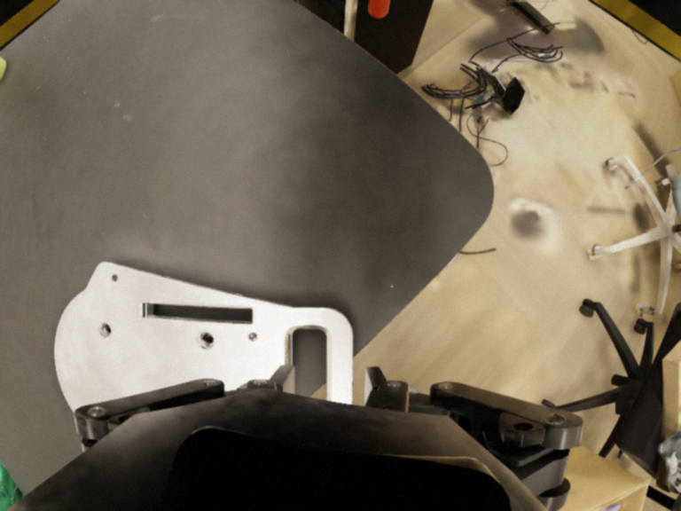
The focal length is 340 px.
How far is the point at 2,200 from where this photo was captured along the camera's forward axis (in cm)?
27.0

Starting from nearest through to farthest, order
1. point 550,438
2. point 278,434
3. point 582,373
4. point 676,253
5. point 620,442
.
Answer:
point 278,434
point 550,438
point 620,442
point 582,373
point 676,253

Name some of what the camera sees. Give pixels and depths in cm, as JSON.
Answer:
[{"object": "black chair", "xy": [645, 413], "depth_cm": 56.2}, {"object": "grey chair", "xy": [668, 228], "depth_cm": 86.2}]

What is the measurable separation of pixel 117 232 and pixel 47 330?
142mm

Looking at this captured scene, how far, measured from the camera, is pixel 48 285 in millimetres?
261

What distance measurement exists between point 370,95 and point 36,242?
385 mm

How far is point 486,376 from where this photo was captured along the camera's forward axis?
1000mm

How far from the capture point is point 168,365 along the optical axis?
23.7 centimetres

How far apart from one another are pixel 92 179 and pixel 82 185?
0.014m

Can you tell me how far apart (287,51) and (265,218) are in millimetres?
173

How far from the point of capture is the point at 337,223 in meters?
0.273

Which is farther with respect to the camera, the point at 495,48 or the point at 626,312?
the point at 495,48

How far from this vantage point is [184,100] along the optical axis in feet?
0.933

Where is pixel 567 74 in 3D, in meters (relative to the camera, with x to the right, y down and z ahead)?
(1.041, -0.830, 1.148)

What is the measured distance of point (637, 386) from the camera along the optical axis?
2.233 ft

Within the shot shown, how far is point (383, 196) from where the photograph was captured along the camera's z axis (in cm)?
27.6

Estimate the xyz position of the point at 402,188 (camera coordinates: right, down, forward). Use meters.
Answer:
(0.052, -0.056, 0.278)
